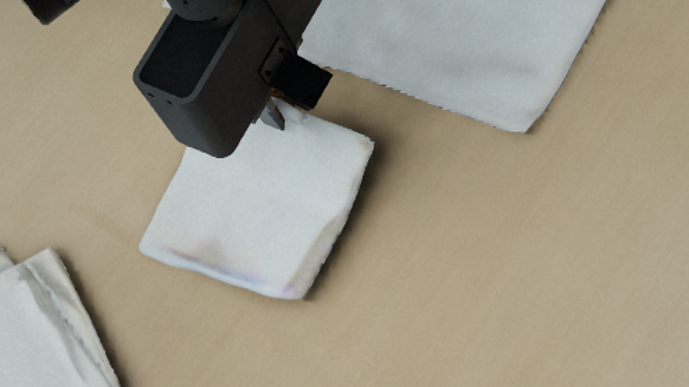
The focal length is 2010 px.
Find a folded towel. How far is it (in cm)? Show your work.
Location: (211, 224)
Edge pixels: (221, 281), (296, 108)
Size in pixels = √((296 - 221)² + (281 - 108)²) = 189 px
Physical size ≈ 13.2 cm
Depth = focal length · physical size / size in pixels = 2010 · 13.2 / 189 = 140.4 cm
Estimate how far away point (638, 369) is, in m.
1.316
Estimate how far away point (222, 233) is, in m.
1.397
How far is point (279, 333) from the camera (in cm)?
136.7
